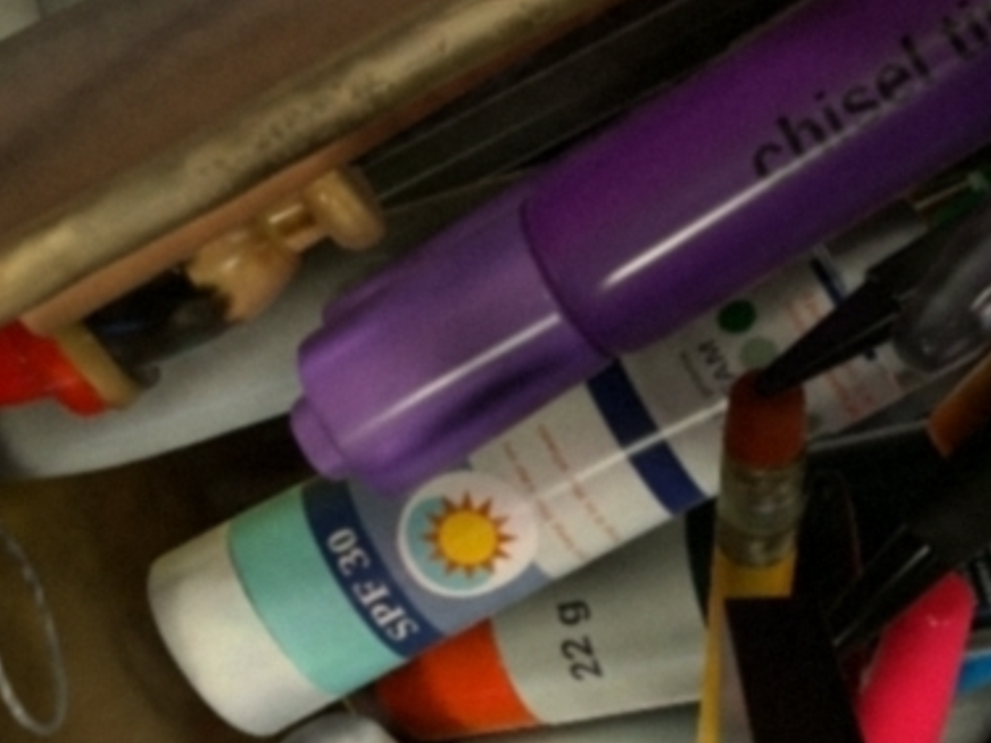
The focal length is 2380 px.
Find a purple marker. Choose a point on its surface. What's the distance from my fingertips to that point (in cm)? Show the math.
Where the fingertips would meet: at (915, 736), depth ≈ 17.0 cm
Purple marker: at (952, 30), depth ≈ 19.5 cm
Ahead = object depth - fingertip depth = 19.5 - 17.0 = 2.5 cm
Right of the fingertips ≈ 0.6 cm
Down from the fingertips ≈ -5.4 cm
Total distance = sqrt(ahead^2 + right^2 + down^2) = sqrt(2.5^2 + 0.6^2 + (-5.4)^2) = 6.0 cm
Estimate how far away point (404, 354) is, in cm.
20.7
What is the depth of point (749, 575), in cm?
21.7
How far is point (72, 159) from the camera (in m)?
0.187
